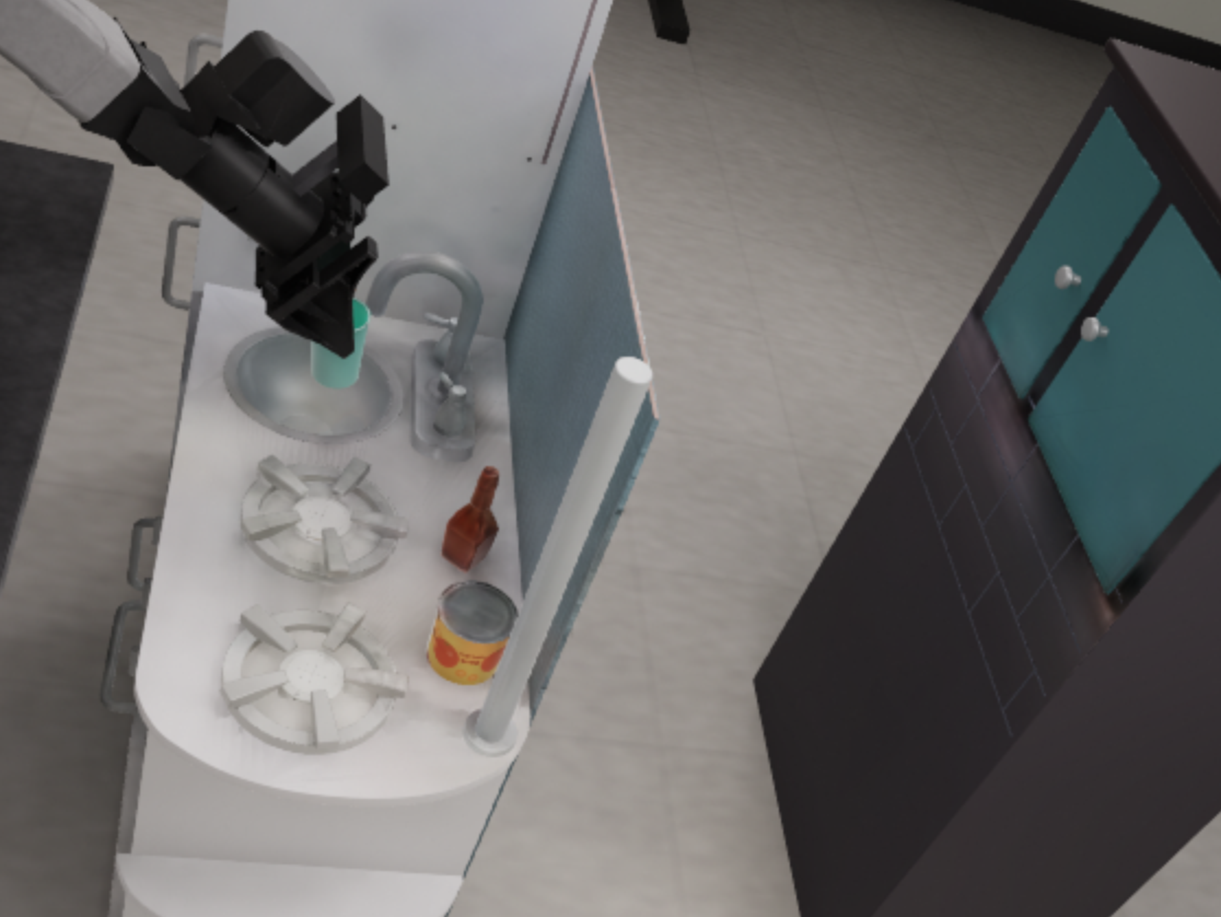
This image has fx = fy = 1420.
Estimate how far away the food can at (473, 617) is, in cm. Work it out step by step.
Actual span ≈ 8.2 cm
Opposite edges: (450, 680), (487, 582)
Span in the image = √((487 − 450)² + (680 − 582)²) = 105 px
Depth = focal length × actual span / span in the image = 1420 × 8.2 / 105 = 110.9 cm
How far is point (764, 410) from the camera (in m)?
2.36
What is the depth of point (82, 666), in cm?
158.8
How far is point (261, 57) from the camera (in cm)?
97.8
